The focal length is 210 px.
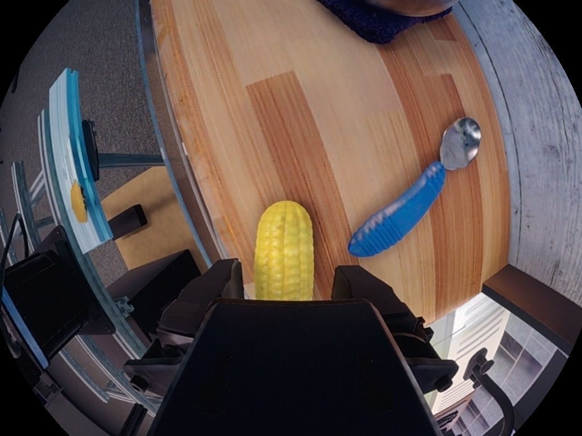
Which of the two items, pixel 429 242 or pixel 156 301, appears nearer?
pixel 429 242

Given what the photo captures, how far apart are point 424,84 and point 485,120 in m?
0.067

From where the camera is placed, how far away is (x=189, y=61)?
0.326 ft

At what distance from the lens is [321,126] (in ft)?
0.367

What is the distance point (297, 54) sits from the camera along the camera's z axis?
10.1 centimetres

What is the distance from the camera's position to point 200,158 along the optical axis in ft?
0.375

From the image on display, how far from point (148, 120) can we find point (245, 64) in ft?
2.329

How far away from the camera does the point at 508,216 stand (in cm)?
12.7

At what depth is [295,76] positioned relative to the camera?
0.344 feet

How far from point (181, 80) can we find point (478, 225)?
240 mm

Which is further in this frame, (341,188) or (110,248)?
(110,248)

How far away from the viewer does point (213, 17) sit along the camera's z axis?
9.2cm

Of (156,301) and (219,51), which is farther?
(156,301)

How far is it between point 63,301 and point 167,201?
40.4 cm

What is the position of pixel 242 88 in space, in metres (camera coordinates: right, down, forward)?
(-0.028, -0.074, 0.106)

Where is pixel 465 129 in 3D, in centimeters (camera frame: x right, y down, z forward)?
(12.3, -6.2, 10.7)

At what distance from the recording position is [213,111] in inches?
4.27

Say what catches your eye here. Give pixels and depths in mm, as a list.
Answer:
- yellow corn cob [290,248]: 97 mm
- blue handled metal spoon [466,146]: 111 mm
